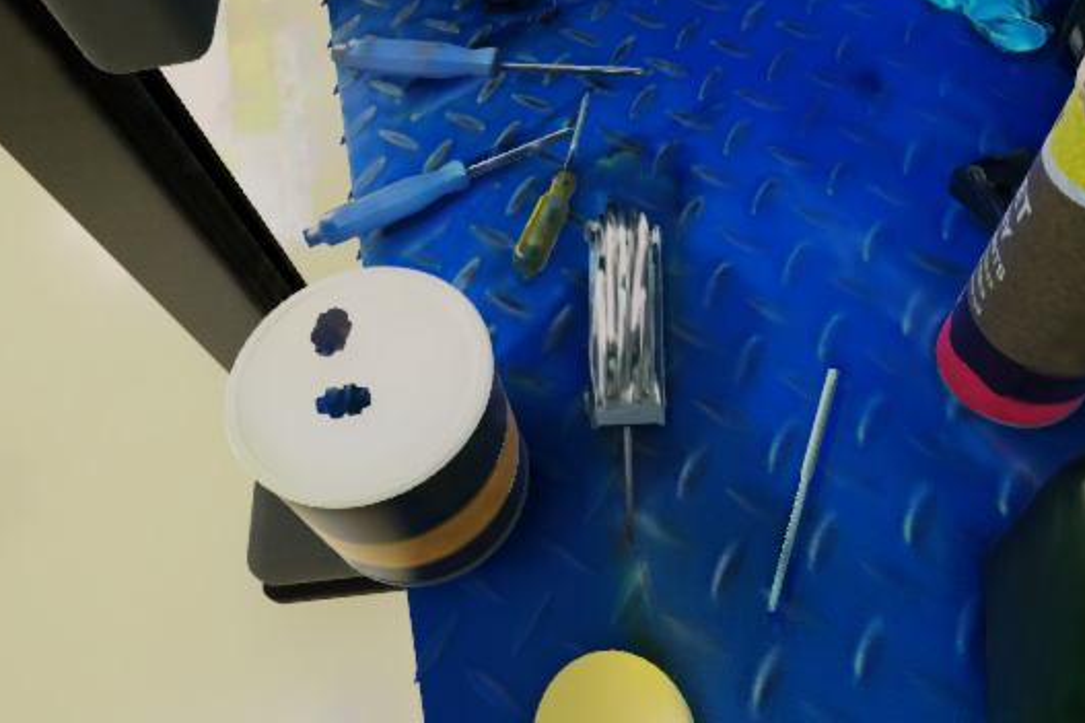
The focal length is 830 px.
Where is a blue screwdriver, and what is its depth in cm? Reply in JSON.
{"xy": [369, 58], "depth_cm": 51.9}
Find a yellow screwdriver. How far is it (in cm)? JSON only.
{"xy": [538, 225], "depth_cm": 43.3}
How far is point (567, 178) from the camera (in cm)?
45.1
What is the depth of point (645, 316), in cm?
39.1
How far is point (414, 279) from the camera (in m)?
0.33
